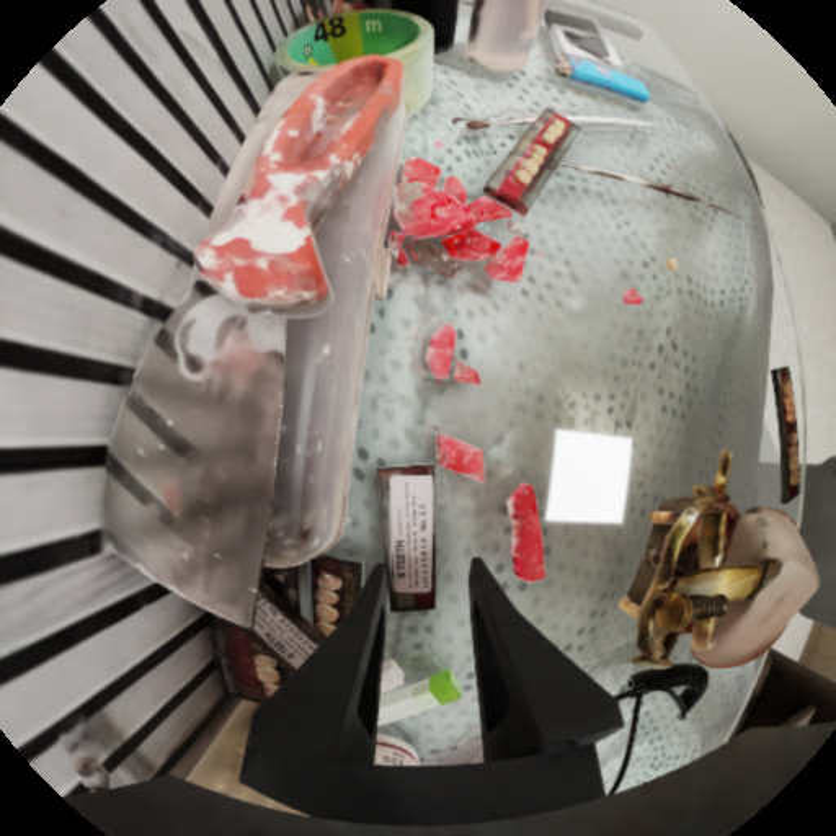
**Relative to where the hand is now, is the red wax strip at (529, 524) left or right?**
right

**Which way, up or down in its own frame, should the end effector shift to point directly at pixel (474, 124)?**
up

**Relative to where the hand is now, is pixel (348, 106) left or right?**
left

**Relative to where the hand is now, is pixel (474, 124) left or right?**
right

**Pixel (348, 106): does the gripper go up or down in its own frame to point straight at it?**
up

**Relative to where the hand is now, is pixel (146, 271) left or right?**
left

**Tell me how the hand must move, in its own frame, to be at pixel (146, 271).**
left: 0.099 meters, then up: 0.109 meters, then forward: 0.024 meters

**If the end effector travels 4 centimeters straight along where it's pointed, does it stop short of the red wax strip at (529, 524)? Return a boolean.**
false

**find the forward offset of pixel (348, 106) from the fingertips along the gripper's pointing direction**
approx. 0.054 meters

